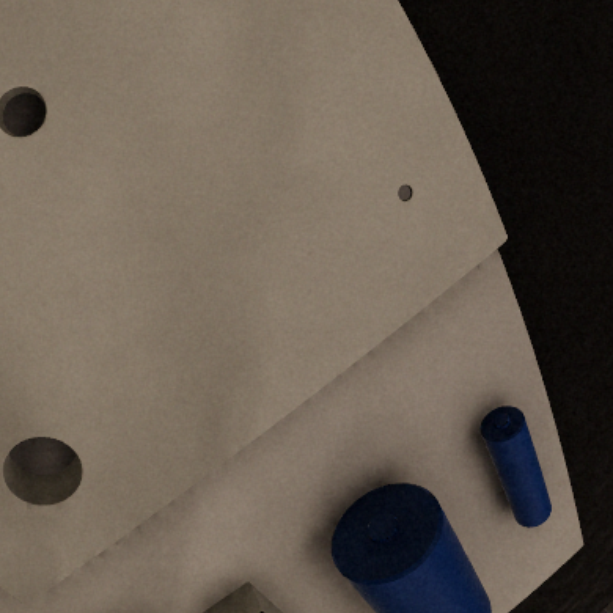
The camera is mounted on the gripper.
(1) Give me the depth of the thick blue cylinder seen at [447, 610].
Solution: About 0.146 meters from the camera.
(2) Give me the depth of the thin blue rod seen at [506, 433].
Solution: About 0.163 meters from the camera.
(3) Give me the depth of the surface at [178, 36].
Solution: About 0.096 meters from the camera.
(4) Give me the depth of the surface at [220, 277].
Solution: About 0.113 meters from the camera.
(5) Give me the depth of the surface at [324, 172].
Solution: About 0.115 meters from the camera.
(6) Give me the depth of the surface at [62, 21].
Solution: About 0.087 meters from the camera.
